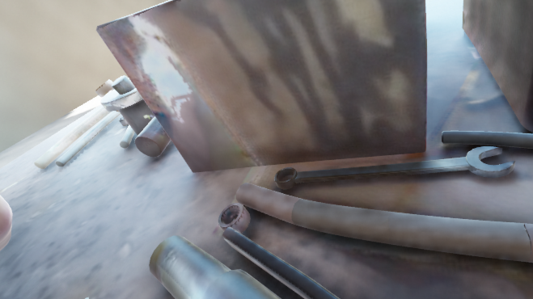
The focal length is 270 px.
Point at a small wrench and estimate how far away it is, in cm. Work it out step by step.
Location: (430, 166)
Edge pixels: (275, 174), (482, 162)
Size in pixels = √((482 - 275)² + (174 - 162)²) = 207 px
Physical size ≈ 8.8 cm
Distance from the camera = focal length · physical size / size in pixels = 270 · 8.8 / 207 = 11.5 cm
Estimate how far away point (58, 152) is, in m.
0.265
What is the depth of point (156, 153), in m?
0.200
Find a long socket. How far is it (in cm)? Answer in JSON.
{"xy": [219, 288], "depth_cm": 7.6}
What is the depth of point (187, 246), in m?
0.101
